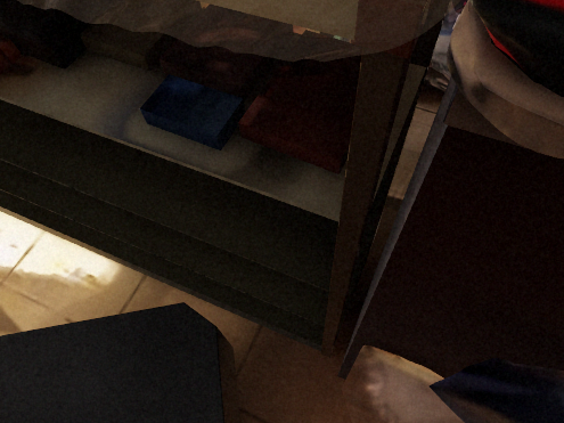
What's the camera depth reading for the dark blue box located at column 187, row 110? around 0.457 m
Please report the distance between the lens and the spot at column 193, row 190. around 0.700 m
How far away does the spot at column 393, row 328 sit from the point where this was shot? around 0.499 m
Where along the depth axis is the spot at column 74, row 328, counting from the camera? around 0.827 m
Is the spot at column 456, row 190 farther from the camera than the spot at column 168, row 309, or is it the other way around? the spot at column 168, row 309
how far away is the spot at column 434, row 417 from the camera in this shot around 0.505 m
